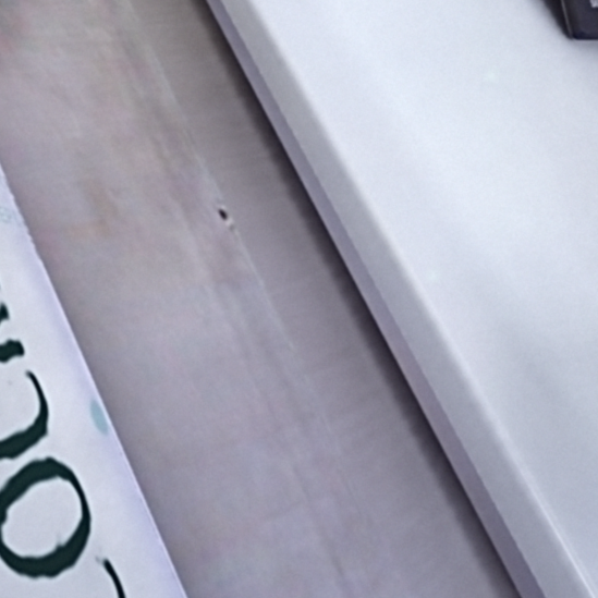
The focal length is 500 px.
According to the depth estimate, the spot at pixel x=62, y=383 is 10 centimeters from the camera.
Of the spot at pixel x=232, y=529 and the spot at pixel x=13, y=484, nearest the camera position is the spot at pixel x=13, y=484.
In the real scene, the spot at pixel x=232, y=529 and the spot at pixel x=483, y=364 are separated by 9 centimeters, point to point.
